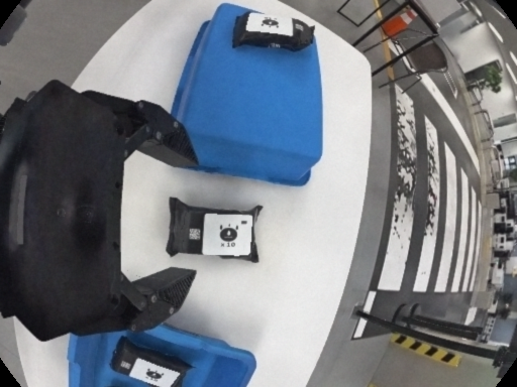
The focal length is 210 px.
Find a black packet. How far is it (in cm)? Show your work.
Location: (224, 226)
Edge pixels: (169, 226), (254, 232)
Size in the image = sqrt((254 - 169)^2 + (232 - 226)^2) = 85 px
True size ≈ 11.1 cm
Distance = focal length * true size / size in the image = 210 * 11.1 / 85 = 27.4 cm
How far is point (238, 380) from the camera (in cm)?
20.7
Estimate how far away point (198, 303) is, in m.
0.272
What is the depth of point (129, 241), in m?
0.249
